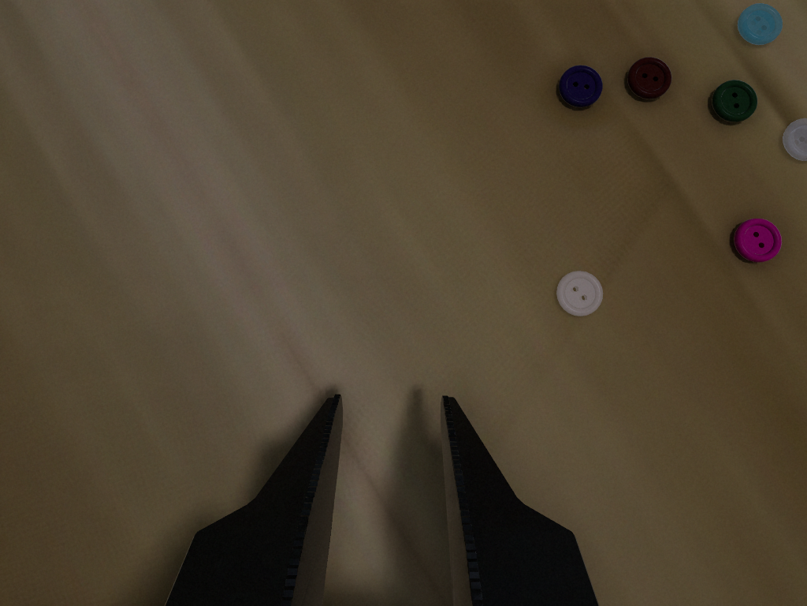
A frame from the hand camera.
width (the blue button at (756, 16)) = 11 mm
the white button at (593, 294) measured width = 11 mm
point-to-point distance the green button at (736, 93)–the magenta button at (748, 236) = 39 mm
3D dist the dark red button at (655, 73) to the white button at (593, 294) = 63 mm
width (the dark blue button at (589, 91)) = 11 mm
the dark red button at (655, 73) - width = 12 mm
